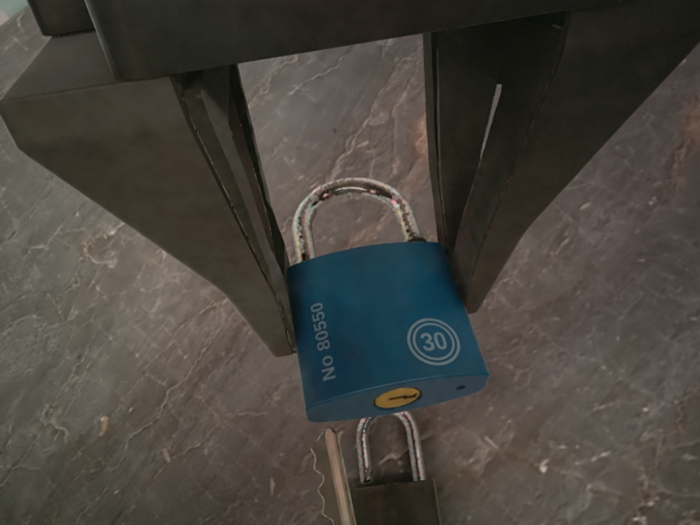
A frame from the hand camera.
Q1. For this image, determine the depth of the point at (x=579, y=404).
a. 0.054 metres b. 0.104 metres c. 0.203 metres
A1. c

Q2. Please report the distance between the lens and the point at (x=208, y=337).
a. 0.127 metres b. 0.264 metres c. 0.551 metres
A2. b

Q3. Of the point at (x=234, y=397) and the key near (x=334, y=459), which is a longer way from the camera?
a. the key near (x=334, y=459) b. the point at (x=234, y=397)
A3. b

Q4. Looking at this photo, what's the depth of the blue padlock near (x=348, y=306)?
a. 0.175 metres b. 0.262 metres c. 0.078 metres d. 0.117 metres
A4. d

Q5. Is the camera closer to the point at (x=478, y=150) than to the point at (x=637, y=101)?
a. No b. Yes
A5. a

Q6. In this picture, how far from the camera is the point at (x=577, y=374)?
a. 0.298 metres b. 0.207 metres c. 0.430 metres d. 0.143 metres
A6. b

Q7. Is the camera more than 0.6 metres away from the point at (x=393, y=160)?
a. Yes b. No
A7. b

